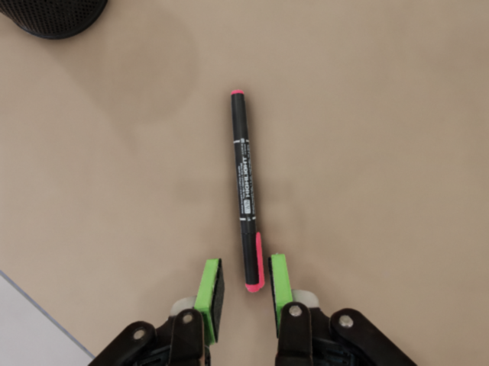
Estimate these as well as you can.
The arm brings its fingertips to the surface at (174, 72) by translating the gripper 5.2 cm to the left, 11.1 cm up and 7.2 cm forward.
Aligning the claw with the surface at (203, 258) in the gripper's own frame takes 3.0 cm to the left and 1.1 cm down.
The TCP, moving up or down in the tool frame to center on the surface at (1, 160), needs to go 5.1 cm up.
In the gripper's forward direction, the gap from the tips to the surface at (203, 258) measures 2.7 cm.
